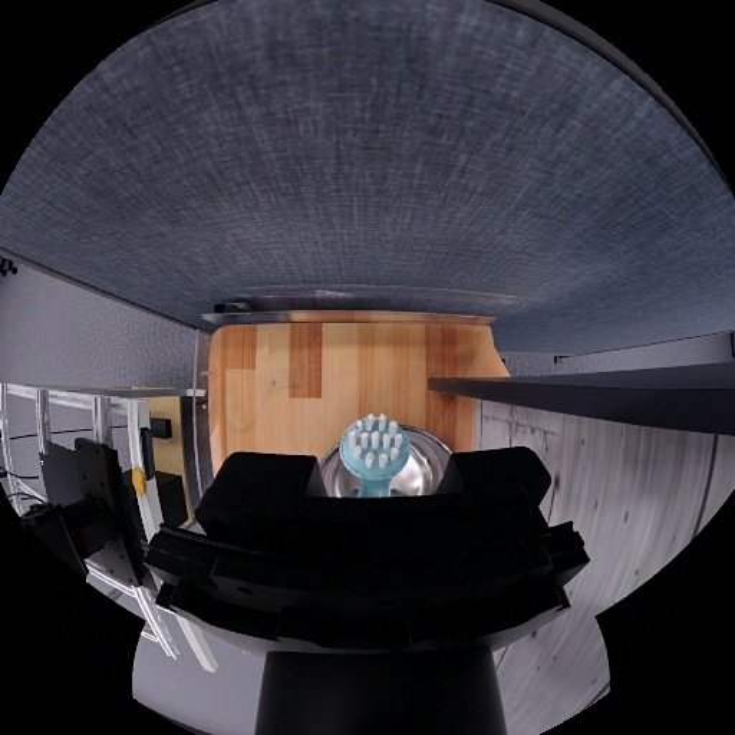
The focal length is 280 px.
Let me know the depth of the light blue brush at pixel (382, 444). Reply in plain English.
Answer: From the viewpoint of this photo, the light blue brush at pixel (382, 444) is 0.16m away.
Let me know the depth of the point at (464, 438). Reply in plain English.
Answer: From the viewpoint of this photo, the point at (464, 438) is 0.24m away.
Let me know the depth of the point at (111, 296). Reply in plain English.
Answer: From the viewpoint of this photo, the point at (111, 296) is 0.20m away.
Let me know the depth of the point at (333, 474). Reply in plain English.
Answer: From the viewpoint of this photo, the point at (333, 474) is 0.23m away.
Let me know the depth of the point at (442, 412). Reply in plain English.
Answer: From the viewpoint of this photo, the point at (442, 412) is 0.24m away.
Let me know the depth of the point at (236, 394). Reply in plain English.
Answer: From the viewpoint of this photo, the point at (236, 394) is 0.23m away.
